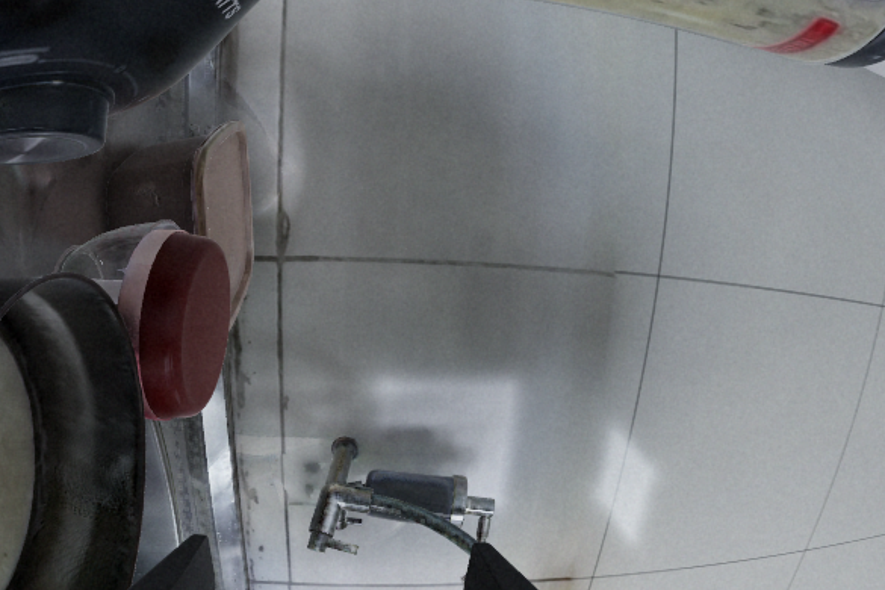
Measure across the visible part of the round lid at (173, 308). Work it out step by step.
Actual size ≈ 11.2 cm
Endpoints: (173, 230), (173, 418)
Size in pixels = 418 - 230 = 188 px
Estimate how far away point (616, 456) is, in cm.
72.5
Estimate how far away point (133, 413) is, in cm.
30.8
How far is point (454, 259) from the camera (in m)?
0.633
